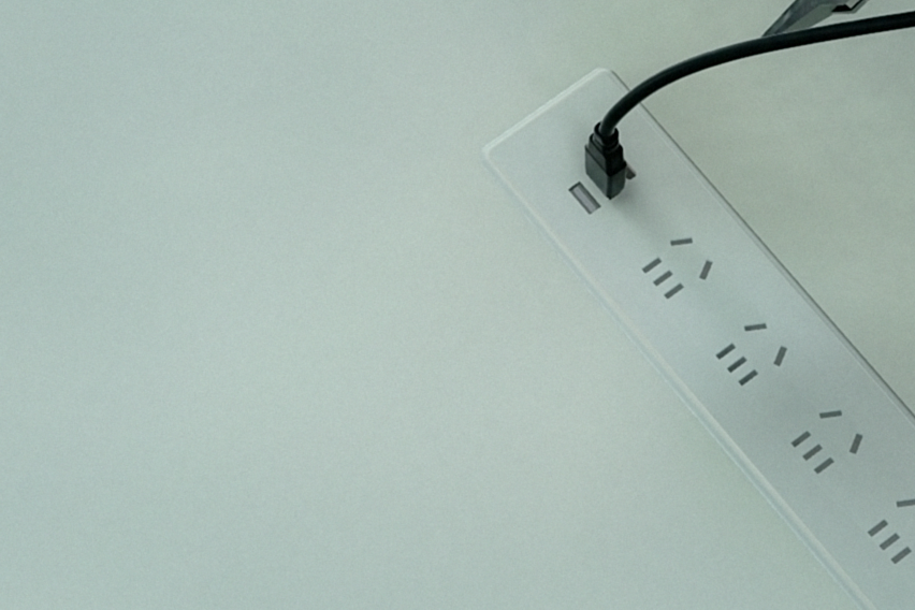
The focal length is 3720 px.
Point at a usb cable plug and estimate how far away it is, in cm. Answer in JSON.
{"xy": [608, 169], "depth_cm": 131.7}
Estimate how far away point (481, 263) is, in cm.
133.4
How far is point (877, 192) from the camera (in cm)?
135.0
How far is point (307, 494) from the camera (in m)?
1.30
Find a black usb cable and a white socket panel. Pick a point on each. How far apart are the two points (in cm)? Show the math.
Black usb cable: at (625, 102), depth ≈ 128.4 cm
White socket panel: at (724, 357), depth ≈ 131.8 cm
Offset in the image plane ≈ 9.5 cm
Depth offset = 131.8 - 128.4 = 3.4 cm
Distance = sqrt(offset in the image plane^2 + depth offset^2) = sqrt(9.5^2 + 3.4^2) = 10.1 cm
